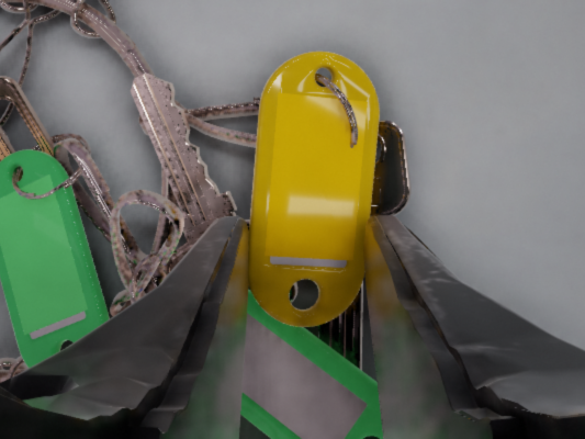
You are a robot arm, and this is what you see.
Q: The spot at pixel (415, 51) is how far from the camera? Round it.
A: 15cm
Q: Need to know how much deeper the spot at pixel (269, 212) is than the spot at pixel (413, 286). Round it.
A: 4cm
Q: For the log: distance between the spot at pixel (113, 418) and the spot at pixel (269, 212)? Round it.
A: 9cm
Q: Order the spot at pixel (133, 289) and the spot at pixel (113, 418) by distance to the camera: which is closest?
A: the spot at pixel (113, 418)
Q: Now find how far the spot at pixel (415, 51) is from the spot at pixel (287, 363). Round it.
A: 6cm
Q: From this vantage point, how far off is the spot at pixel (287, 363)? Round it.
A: 15cm
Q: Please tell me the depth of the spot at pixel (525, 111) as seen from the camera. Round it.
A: 14cm
